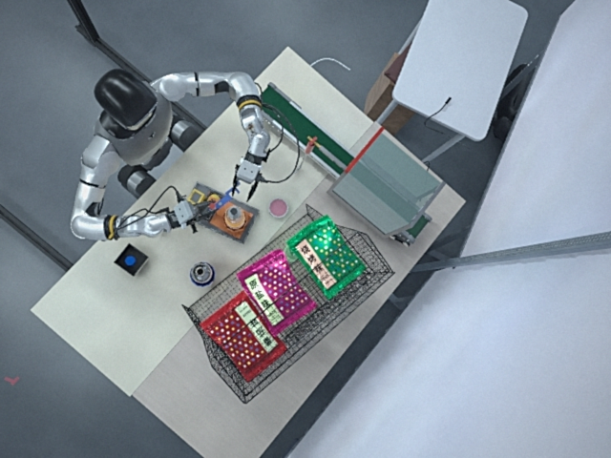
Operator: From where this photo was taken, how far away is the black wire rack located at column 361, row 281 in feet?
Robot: 5.0 ft
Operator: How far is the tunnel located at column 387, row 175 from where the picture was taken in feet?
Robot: 4.7 ft
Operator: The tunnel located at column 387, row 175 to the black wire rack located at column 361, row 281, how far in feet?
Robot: 1.1 ft
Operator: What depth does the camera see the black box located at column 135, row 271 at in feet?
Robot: 5.2 ft
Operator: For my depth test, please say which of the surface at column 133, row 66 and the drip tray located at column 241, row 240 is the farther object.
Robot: The surface at column 133, row 66
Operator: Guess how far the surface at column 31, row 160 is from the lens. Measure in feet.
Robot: 7.7 ft
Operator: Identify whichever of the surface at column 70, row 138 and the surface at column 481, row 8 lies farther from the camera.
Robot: The surface at column 70, row 138
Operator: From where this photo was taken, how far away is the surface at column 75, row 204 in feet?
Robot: 4.5 ft
